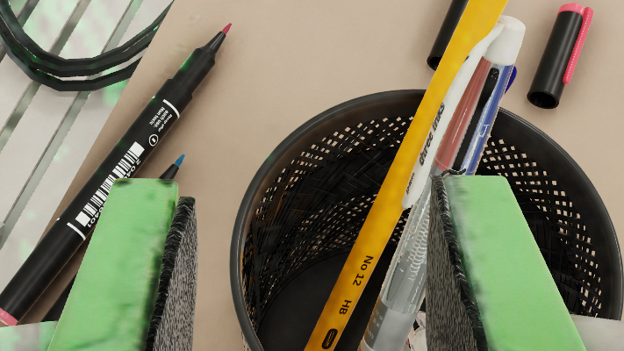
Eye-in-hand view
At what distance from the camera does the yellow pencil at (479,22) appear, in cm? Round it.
20 cm, roughly.
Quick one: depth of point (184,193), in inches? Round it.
Roughly 12 in from the viewpoint.
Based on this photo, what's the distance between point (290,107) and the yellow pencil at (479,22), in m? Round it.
Best guess: 0.14 m.
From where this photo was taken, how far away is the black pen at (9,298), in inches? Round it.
I'd say 11 in.
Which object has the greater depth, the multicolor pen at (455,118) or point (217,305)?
Point (217,305).
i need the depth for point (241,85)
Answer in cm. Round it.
Roughly 33 cm from the viewpoint.
